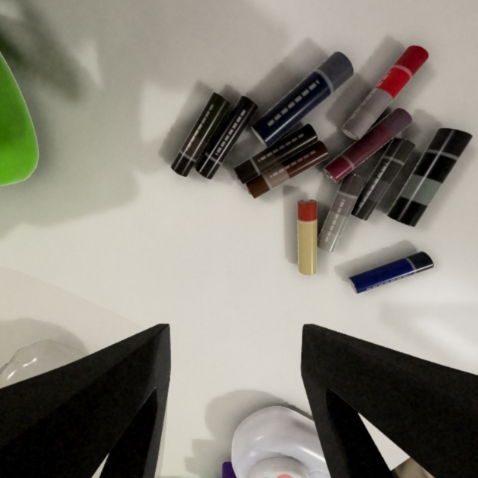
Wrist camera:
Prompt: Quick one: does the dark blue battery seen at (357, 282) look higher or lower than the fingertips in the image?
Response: higher

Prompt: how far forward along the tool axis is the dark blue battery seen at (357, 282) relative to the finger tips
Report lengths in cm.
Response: approx. 8.2 cm

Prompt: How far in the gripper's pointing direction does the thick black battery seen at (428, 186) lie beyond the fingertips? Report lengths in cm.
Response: approx. 6.5 cm

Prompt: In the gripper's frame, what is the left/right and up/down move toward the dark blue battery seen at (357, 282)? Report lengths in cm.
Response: right: 7.8 cm, down: 1.5 cm

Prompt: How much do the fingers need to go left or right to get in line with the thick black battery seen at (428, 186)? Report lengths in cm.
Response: right: 10.0 cm

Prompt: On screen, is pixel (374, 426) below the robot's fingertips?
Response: yes

